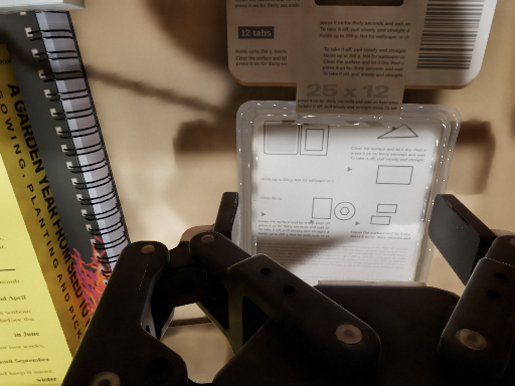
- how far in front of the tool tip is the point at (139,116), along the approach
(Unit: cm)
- About 1.5 cm.
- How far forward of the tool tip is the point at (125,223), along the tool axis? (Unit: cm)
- About 1.0 cm.
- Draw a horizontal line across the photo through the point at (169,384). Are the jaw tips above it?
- Yes.
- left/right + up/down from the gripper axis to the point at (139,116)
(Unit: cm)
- Left by 9.4 cm, then up by 3.7 cm.
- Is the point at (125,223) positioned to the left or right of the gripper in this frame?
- Left.
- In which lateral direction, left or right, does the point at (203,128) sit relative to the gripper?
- Left.
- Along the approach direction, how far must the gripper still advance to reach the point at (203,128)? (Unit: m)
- About 0.014 m.
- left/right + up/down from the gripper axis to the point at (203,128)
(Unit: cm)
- Left by 6.3 cm, then up by 3.1 cm.
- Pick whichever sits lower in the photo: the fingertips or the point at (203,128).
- The fingertips.
